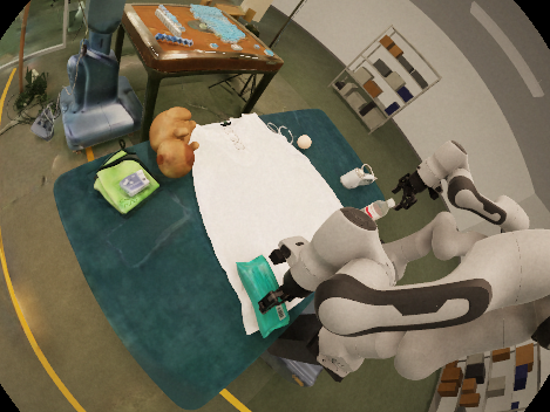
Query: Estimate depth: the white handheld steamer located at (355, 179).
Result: 994 mm.
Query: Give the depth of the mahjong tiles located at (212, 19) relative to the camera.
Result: 1204 mm.
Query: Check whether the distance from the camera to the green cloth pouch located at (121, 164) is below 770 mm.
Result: Yep.
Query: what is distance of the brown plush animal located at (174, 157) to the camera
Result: 519 mm.
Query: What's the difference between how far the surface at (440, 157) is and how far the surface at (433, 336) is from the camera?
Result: 240 mm.
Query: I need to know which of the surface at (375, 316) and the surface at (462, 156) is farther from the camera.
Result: The surface at (462, 156).
